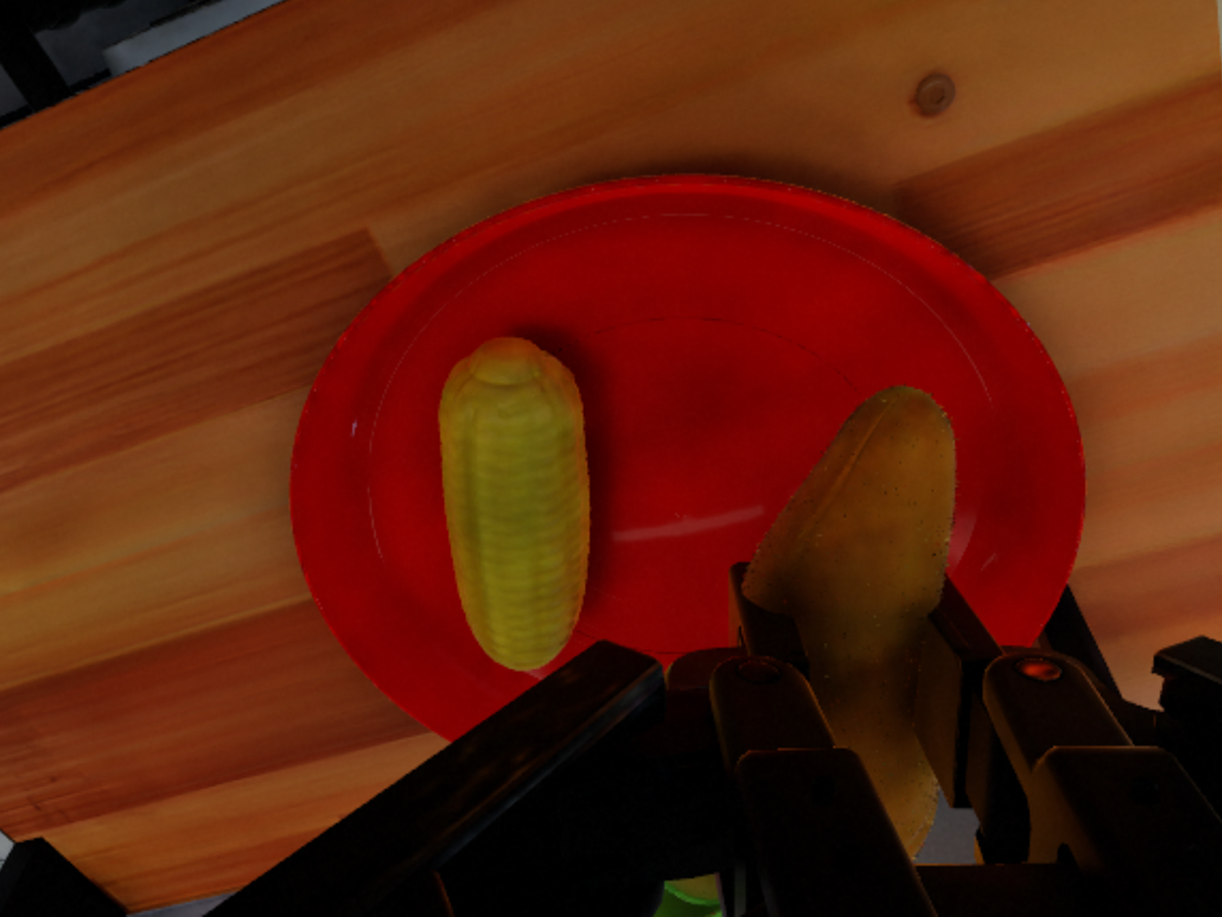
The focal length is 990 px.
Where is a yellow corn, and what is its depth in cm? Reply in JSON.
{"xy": [537, 482], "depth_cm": 21.0}
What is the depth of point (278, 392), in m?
0.24
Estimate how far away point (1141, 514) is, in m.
0.25
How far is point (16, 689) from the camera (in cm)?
29.5
